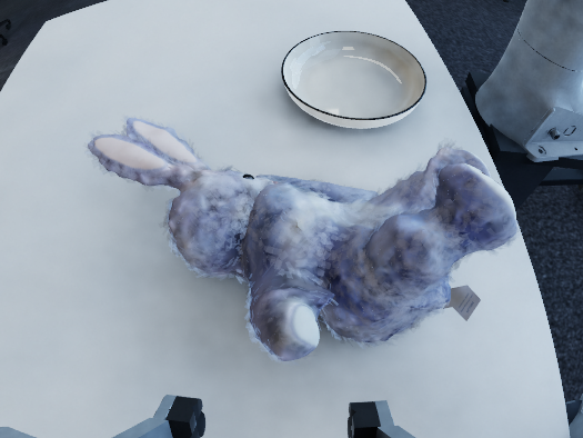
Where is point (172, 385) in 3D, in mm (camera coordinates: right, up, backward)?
(-106, -146, -287)

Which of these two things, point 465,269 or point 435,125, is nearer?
point 465,269

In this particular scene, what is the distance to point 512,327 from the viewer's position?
0.961 feet

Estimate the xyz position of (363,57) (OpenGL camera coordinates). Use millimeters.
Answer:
(100, 228, -469)

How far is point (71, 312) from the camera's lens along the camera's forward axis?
32.1 centimetres

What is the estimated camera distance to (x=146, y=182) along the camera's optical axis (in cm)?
29.0

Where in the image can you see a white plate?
(363,91)

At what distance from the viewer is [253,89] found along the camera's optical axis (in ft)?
1.494

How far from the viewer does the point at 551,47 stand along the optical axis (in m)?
0.316

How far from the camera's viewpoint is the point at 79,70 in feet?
1.704

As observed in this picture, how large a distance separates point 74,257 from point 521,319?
469 mm

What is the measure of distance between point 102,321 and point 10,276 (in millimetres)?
157

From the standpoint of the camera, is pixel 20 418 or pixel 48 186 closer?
pixel 20 418

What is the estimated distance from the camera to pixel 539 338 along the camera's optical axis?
0.284 meters

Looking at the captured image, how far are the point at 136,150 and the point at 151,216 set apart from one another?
0.093 m

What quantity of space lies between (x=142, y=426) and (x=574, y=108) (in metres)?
0.554

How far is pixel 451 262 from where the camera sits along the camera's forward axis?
0.208 m

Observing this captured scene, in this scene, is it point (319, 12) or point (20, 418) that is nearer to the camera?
point (20, 418)

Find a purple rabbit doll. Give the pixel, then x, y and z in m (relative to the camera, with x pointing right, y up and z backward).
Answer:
(408, 240), at (0.065, -0.012, -0.196)
